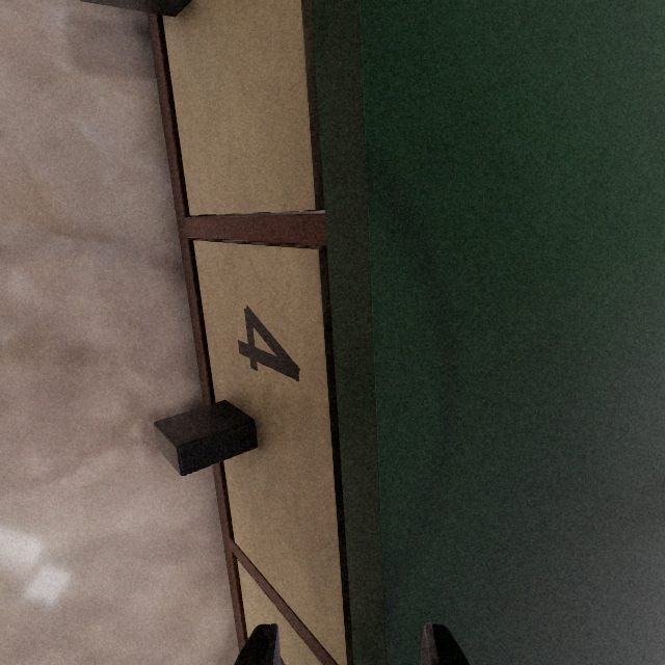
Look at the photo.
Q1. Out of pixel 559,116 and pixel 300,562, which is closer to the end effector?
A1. I'd say pixel 300,562.

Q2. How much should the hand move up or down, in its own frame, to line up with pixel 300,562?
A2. Move 1.4 cm down.

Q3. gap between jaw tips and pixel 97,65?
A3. Around 15.3 cm to pixel 97,65.

